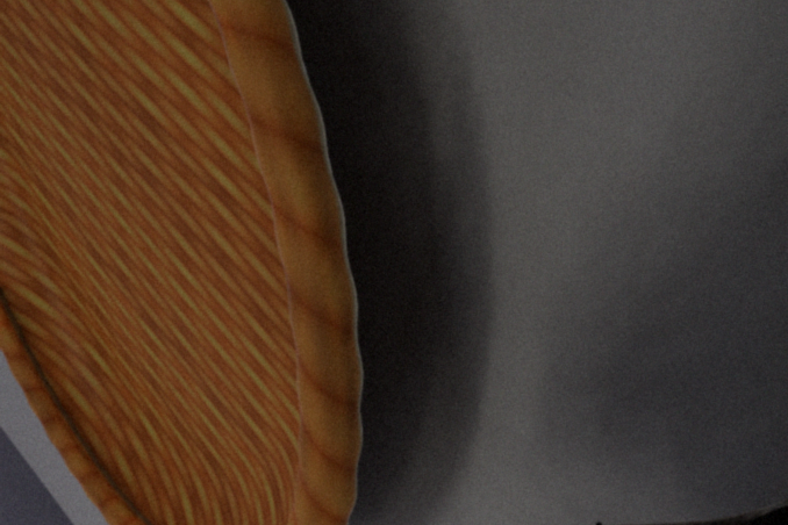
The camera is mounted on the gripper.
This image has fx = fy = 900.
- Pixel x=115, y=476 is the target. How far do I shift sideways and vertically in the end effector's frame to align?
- Move the gripper 7.1 cm to the left and 7.7 cm down.
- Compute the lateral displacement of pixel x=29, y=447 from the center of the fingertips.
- 16.6 cm to the left or so.
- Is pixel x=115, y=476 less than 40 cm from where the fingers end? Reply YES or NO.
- YES
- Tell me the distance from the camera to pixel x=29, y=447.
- Looks like 37.8 cm.
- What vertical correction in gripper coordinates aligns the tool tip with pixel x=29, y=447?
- You'd move 16.6 cm down.
